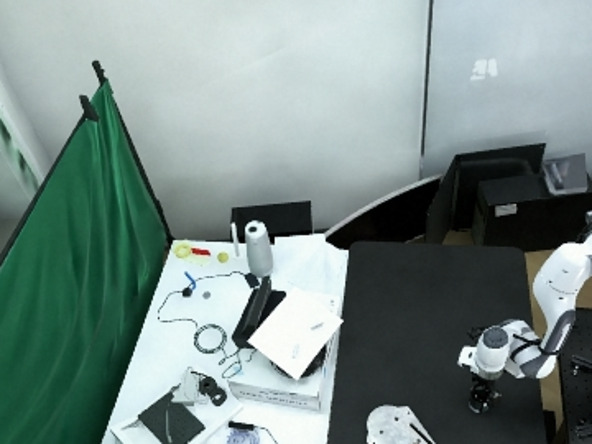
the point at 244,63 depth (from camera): 2.86 m.
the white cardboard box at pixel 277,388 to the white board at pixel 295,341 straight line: 0.17 m.
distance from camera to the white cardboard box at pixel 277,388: 2.18 m.
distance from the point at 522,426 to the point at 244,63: 1.85 m.
